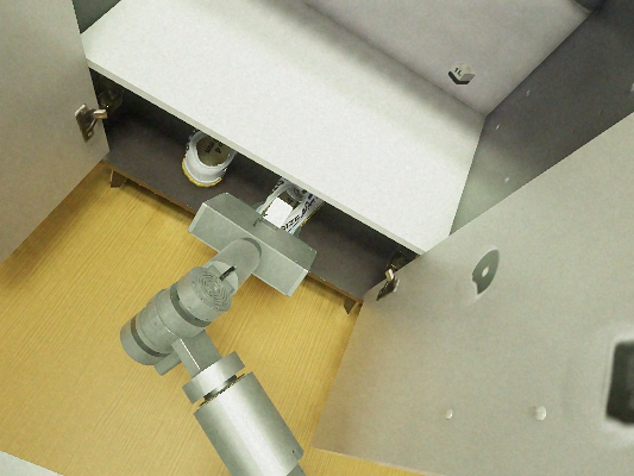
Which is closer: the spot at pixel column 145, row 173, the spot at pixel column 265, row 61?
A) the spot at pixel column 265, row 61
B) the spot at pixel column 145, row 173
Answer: A
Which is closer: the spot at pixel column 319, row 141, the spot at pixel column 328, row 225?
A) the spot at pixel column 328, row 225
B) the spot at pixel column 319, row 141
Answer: B
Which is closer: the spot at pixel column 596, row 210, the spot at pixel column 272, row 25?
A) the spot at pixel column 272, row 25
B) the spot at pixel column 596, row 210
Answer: B
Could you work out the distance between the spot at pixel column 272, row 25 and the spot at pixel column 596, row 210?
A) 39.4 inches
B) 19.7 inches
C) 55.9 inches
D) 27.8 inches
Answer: B
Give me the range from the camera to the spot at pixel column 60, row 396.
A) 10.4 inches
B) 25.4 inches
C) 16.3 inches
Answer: B
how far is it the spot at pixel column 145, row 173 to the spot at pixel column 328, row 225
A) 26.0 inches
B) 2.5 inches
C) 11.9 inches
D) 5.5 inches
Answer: C
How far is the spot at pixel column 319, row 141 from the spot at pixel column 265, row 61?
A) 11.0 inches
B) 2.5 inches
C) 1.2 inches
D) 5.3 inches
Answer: D
